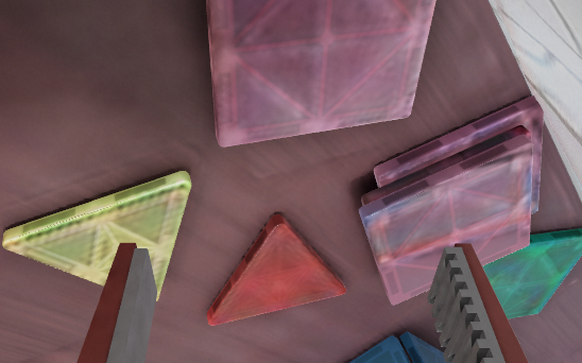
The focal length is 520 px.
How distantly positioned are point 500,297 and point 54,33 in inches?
11.17

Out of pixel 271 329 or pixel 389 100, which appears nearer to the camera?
pixel 389 100

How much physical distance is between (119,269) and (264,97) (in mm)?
81

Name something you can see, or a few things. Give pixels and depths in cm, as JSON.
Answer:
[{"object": "red triangle tile", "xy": [272, 265], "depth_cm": 23.4}, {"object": "yellow triangle tile", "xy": [97, 228], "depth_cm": 18.8}, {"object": "pink square tile", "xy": [281, 50], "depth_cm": 16.3}]

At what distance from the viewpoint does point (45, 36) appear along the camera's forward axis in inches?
5.67

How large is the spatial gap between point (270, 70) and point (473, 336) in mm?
100

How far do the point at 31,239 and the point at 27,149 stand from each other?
36 mm

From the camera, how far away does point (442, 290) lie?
0.412 feet

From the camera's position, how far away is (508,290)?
0.315 metres

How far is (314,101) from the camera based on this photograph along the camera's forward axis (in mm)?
181

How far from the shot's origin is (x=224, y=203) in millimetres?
208

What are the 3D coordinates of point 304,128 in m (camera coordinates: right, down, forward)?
(0.005, -0.019, 0.187)

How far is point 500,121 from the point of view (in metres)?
0.217

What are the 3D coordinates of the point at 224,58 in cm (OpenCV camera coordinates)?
(-2.1, -3.8, 15.9)

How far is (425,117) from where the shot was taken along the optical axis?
0.692 ft

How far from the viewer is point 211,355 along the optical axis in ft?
0.915

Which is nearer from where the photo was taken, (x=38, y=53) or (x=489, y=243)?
(x=38, y=53)

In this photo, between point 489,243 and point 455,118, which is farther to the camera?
point 489,243
